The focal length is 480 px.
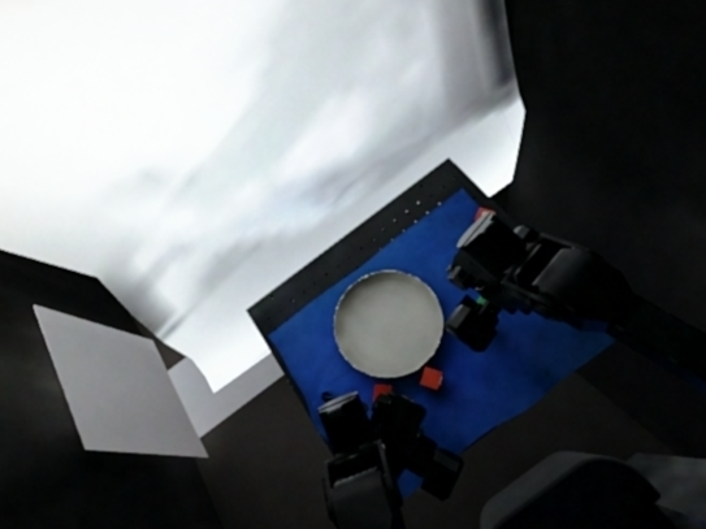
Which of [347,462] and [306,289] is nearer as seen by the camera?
[347,462]

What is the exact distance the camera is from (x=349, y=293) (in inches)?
35.91

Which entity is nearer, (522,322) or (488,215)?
(488,215)

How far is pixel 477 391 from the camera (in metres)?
0.82

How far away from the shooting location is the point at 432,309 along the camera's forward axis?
0.88 m

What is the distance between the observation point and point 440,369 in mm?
850

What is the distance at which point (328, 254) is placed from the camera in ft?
3.20

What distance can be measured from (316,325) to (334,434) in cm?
35.8

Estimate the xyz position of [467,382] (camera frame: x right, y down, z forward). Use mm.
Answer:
(196, 203, 834)

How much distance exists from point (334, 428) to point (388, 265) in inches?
16.57

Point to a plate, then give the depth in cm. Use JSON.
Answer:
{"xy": [402, 317], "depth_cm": 89.2}

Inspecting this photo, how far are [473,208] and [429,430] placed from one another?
41.9 cm

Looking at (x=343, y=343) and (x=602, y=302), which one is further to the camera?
(x=343, y=343)

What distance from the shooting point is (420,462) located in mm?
668

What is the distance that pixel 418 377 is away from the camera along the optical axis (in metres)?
0.85

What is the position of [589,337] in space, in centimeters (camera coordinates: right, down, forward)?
(39.1, 12.1, 81.6)

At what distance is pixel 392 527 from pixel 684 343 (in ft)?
1.07

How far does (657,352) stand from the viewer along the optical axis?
17.93 inches
